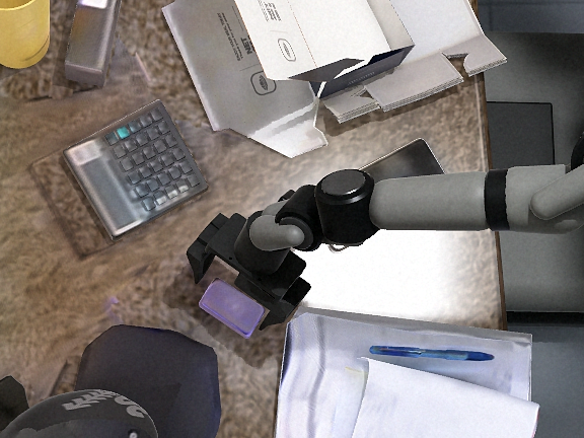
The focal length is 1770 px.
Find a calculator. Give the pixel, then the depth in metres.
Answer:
(150,179), 2.099 metres

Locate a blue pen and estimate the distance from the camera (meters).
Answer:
(462,355), 2.064 meters

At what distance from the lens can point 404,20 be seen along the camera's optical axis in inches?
86.35

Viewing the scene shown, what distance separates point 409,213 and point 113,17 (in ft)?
1.653

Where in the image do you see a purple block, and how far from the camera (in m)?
(228, 307), 2.057 m

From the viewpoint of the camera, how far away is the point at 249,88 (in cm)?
215.1

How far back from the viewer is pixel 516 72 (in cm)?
291.0

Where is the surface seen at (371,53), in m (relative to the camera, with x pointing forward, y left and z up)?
(2.177, -0.098, 0.204)

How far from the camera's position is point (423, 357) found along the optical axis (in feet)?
6.790

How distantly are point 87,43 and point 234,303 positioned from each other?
0.357 m

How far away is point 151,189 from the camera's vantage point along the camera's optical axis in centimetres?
209.5

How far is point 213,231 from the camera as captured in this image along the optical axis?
2005 millimetres

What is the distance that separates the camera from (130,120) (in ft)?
6.956

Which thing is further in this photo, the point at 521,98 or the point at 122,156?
the point at 521,98

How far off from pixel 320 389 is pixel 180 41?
462 millimetres

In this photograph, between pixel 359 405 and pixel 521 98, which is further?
pixel 521 98

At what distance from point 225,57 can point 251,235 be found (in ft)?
1.059

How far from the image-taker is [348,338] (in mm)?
2064

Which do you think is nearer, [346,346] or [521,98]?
[346,346]

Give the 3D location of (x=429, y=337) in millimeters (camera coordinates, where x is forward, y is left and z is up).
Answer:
(2078, -161, -139)
